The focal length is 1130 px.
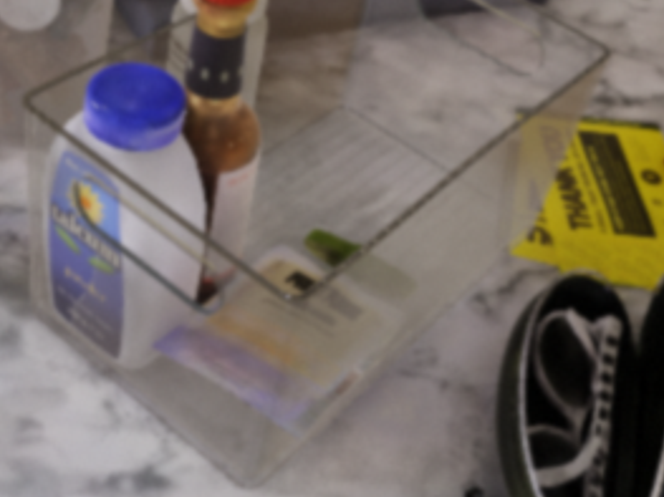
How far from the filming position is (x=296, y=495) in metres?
0.499

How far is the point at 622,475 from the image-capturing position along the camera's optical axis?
52.1 cm

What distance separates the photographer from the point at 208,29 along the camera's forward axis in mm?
456

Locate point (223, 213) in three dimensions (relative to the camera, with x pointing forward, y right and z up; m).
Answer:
(0.511, -0.049, 0.016)

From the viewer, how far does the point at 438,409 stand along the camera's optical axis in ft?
1.791

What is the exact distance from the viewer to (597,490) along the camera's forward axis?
498mm

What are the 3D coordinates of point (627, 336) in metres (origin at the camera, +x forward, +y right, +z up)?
(0.574, 0.149, -0.044)

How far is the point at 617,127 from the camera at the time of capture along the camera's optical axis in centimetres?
73.2

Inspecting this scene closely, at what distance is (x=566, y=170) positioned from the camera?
689mm

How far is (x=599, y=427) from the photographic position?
1.684 ft
